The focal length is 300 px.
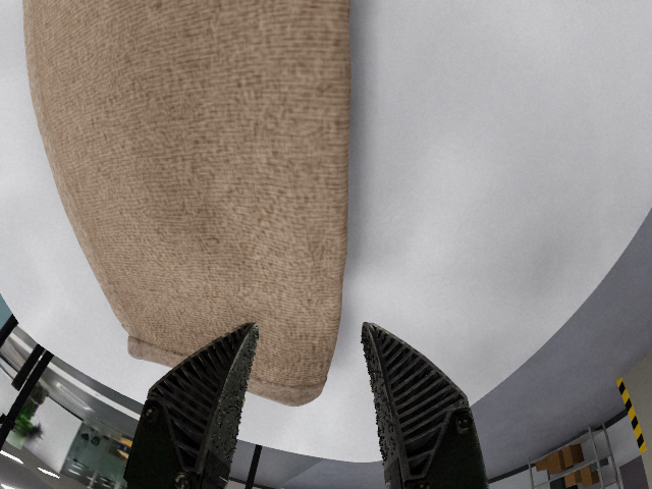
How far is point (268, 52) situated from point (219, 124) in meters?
0.03

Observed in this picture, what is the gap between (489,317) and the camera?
0.473 ft

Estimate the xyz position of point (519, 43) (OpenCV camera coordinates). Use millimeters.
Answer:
(65, -68, 70)

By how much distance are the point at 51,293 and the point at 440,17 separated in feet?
1.14

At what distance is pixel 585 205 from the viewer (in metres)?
0.10

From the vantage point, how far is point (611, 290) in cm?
105.8

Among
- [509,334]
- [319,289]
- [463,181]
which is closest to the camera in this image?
[463,181]

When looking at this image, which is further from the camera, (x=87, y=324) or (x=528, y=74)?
(x=87, y=324)

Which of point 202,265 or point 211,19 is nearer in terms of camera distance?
point 211,19

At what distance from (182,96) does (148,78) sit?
0.02 m

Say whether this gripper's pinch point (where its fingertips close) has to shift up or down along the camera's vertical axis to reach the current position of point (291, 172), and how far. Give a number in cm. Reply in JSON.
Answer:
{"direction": "up", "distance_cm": 5.7}

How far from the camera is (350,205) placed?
115mm

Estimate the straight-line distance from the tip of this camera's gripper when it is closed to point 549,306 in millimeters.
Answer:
136

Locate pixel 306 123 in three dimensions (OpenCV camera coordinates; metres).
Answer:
(-0.006, -0.037, 0.087)

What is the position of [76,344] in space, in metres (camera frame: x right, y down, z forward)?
(-0.296, 0.119, 0.254)

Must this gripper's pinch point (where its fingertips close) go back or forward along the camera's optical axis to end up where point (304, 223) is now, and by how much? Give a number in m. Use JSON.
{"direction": "back", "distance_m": 0.020}

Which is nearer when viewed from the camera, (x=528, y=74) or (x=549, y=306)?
(x=528, y=74)

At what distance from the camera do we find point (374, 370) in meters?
0.11

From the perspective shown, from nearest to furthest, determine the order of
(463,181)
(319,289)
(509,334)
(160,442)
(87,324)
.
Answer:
(160,442) → (463,181) → (319,289) → (509,334) → (87,324)

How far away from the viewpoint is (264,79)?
8.1 cm

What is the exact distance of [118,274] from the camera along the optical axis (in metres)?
0.15

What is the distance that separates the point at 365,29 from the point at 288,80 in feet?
0.10

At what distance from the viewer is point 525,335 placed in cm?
15.1

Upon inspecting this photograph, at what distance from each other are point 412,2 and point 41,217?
0.25 metres

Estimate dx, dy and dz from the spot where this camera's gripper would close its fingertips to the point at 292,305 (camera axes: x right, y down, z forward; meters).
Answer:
(-0.008, -0.006, 0.008)

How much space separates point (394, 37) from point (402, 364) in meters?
0.11

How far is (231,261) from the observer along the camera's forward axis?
13.0cm
